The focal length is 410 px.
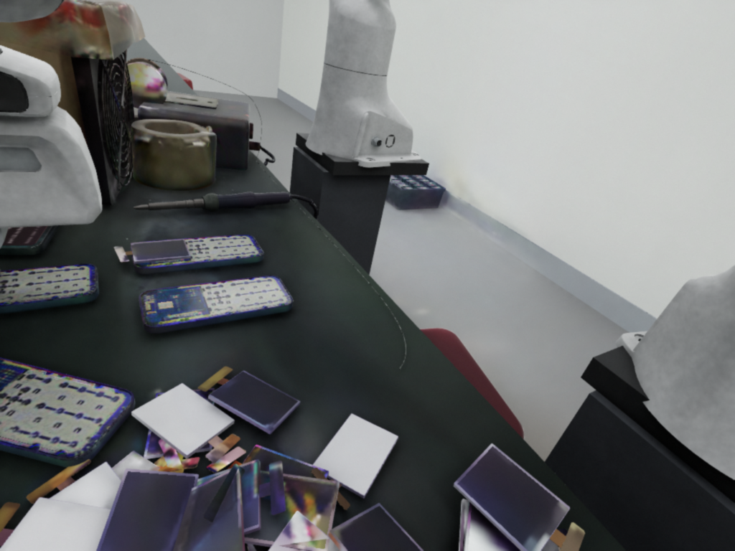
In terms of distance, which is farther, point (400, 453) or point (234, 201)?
point (234, 201)

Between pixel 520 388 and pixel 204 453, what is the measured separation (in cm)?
142.2

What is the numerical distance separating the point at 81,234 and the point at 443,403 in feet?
1.21

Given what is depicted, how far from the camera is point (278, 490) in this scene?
0.645 ft

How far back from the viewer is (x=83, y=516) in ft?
0.60

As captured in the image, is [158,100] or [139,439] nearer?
[139,439]

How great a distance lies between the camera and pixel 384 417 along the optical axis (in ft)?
0.90

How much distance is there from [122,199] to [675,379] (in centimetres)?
55.8

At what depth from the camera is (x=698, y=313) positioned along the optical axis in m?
0.29

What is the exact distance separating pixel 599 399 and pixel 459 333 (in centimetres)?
136.8

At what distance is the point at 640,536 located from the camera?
31.4 cm

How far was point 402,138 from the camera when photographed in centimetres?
75.8

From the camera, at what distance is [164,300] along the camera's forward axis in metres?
0.32

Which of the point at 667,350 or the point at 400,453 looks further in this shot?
the point at 667,350

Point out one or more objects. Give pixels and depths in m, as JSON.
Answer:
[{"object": "hollow cylinder", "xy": [160, 153], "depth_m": 0.489}, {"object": "circuit board", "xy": [58, 429], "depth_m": 0.216}, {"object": "loose screen", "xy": [170, 422], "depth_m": 0.232}]

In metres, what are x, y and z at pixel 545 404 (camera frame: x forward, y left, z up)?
(1.416, -0.618, -0.449)

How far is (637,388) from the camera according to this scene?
0.31m

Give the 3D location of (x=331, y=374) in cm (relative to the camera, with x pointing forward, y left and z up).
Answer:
(29.8, 2.6, -7.2)
